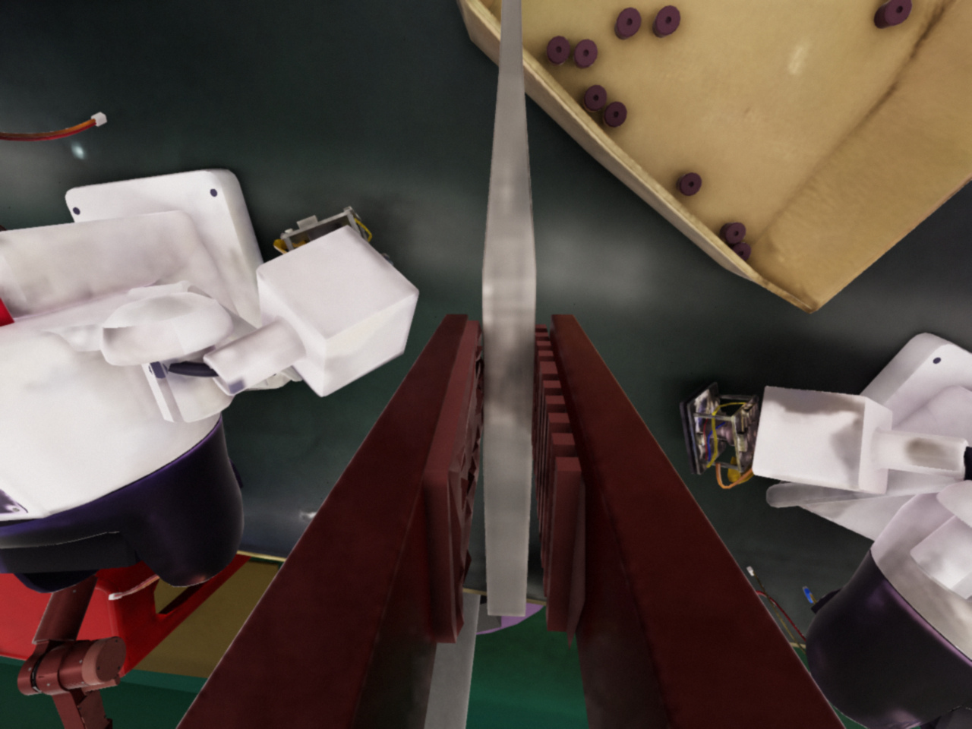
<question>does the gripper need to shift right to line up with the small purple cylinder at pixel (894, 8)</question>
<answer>yes</answer>
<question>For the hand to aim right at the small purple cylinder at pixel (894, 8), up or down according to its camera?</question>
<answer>up</answer>
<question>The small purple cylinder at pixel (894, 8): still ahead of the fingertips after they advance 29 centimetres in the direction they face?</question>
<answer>no</answer>
